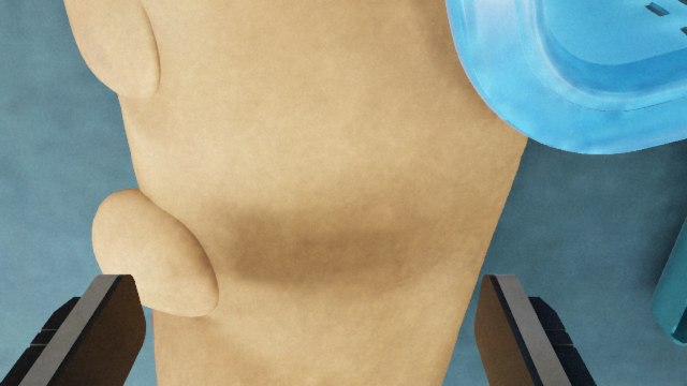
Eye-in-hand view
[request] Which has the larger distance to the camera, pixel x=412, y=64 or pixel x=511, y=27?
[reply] Pixel x=412, y=64
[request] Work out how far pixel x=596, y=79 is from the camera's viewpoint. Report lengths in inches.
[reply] Approximately 4.1 inches
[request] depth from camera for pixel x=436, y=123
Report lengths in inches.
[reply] Approximately 4.9 inches
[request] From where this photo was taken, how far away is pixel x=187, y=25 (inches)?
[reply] Approximately 4.6 inches
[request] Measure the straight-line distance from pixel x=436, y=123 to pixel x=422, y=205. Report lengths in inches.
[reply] Approximately 0.9 inches
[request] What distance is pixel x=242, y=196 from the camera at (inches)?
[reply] Approximately 5.1 inches
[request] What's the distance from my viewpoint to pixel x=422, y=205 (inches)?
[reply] Approximately 5.2 inches
